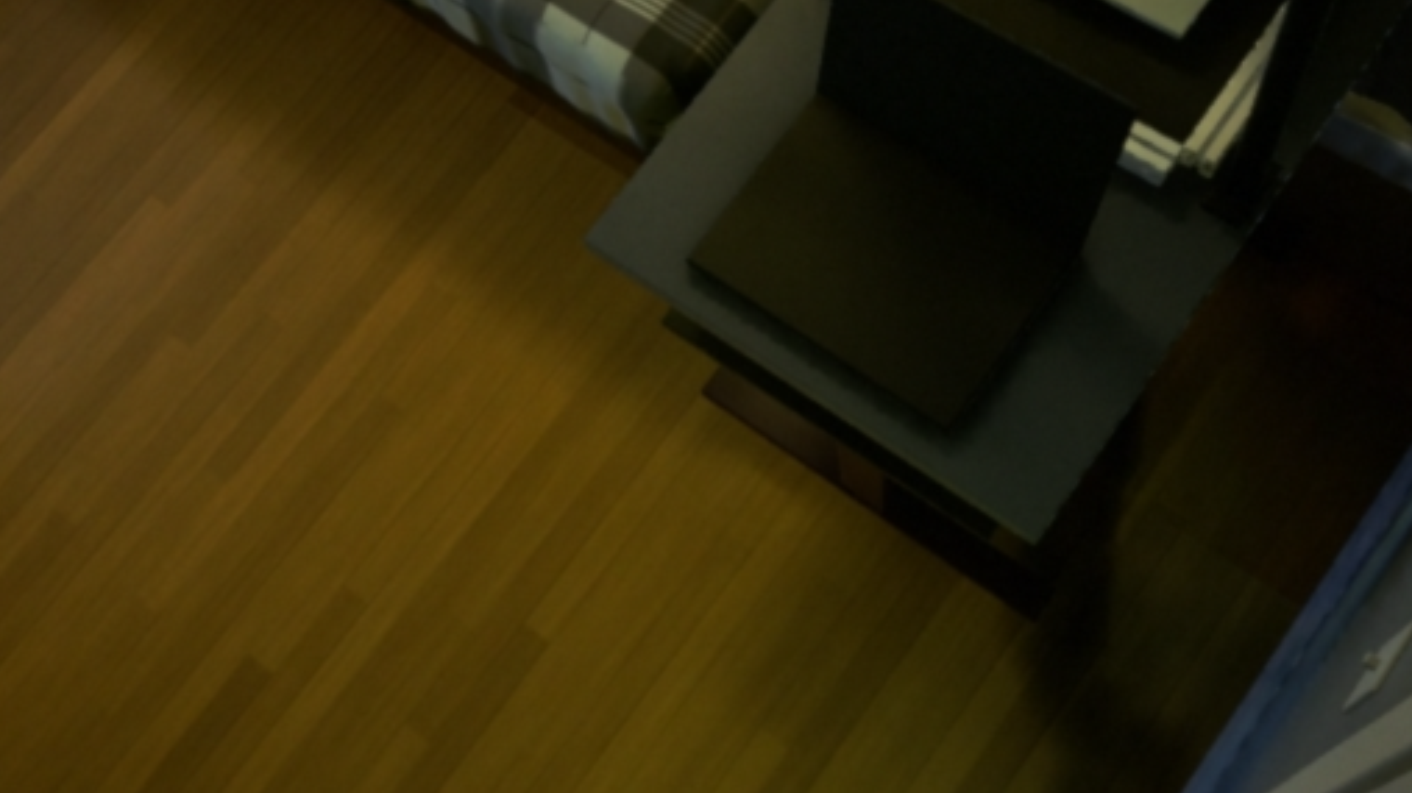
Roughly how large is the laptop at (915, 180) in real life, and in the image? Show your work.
Actual size ≈ 40.6 cm
Edge pixels: (821, 353), (998, 30)
Apparent size = sqrt((998 - 821)^2 + (353 - 30)^2) = 368 px
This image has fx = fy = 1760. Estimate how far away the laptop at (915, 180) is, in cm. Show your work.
Distance from the camera = focal length * actual size / apparent size = 1760 * 40.6 / 368 = 194.2 cm
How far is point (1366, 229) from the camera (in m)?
2.62
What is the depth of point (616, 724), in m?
2.74
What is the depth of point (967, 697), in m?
2.66
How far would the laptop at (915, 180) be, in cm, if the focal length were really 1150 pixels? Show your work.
Distance from the camera = focal length * actual size / apparent size = 1150 * 40.6 / 368 = 126.9 cm
